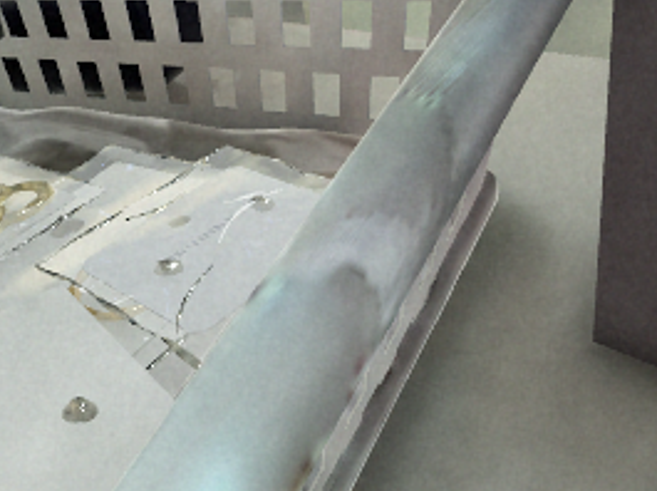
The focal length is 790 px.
Which sits in front relative to the camera, pixel column 549, row 21 or pixel column 630, row 239? -> Pixel column 549, row 21
Which sits in front relative to the camera, pixel column 11, row 68 or pixel column 328, row 221? -> Pixel column 328, row 221
Which sits in front relative to the camera, pixel column 78, row 487 or pixel column 633, row 281? -> Pixel column 78, row 487
Estimate the real-world distance between pixel column 328, row 221 and pixel column 633, row 281. -> 8.0 centimeters
Compute the depth of pixel column 65, row 385 in camera coordinates. -> 11.1 centimeters
